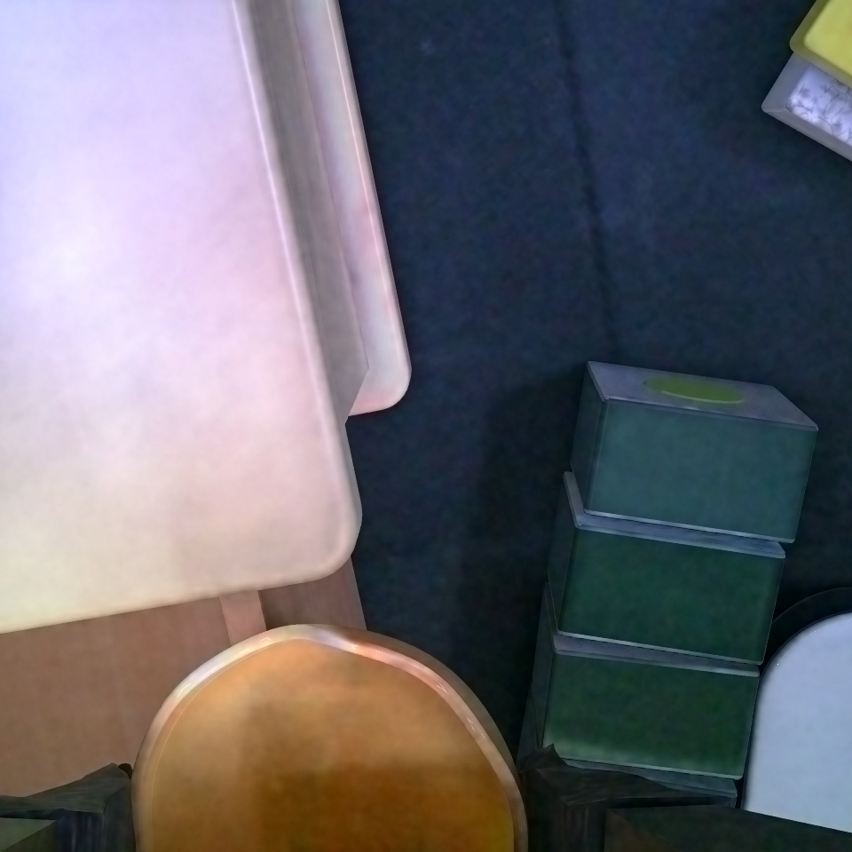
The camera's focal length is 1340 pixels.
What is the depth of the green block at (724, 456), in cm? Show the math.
True span: about 4.4 cm
Opposite edges: (574, 435), (809, 468)
Span in pixels = sqrt((809 - 574)^2 + (468 - 435)^2) = 237 px
Depth = focal length * true span / span in pixels = 1340 * 4.4 / 237 = 24.9 cm
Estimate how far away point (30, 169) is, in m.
0.154
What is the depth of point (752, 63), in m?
0.247
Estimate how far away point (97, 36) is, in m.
0.150
